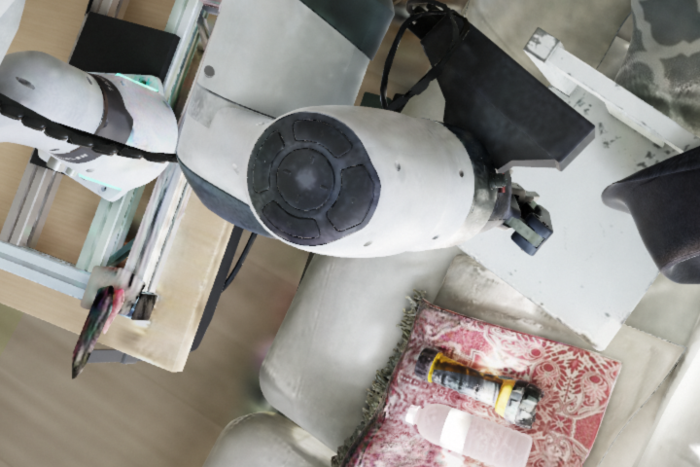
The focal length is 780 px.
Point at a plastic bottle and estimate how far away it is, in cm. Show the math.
Position in the image: (472, 443)
Edges: (415, 415), (528, 456)
Size in pixels = √((528 − 415)² + (456 − 415)²) = 120 px
Actual size ≈ 18.6 cm
Distance from the camera = focal length × actual size ÷ size in pixels = 780 × 18.6 ÷ 120 = 120.9 cm
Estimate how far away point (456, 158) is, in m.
0.485
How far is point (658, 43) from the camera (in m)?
1.140
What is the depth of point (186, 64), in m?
1.165
